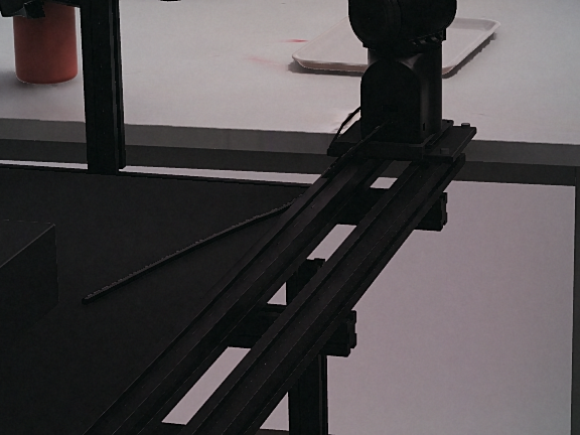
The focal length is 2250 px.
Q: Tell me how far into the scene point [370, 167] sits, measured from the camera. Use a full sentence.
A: Point [370, 167] is at a depth of 7.1 feet.
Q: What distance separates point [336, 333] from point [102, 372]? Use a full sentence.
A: Taking depth into account, point [336, 333] and point [102, 372] are 0.7 feet apart.
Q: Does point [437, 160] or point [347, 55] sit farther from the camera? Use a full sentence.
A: Seen from the camera, of point [437, 160] and point [347, 55] the further one is point [347, 55].
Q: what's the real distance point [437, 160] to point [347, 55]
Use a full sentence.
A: As the crow flies, point [437, 160] to point [347, 55] is 1.7 feet.
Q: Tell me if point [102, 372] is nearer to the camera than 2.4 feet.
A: No
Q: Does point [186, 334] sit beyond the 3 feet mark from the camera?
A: Yes
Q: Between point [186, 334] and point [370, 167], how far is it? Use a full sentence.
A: Measured point to point, point [370, 167] and point [186, 334] are 1.7 feet apart.
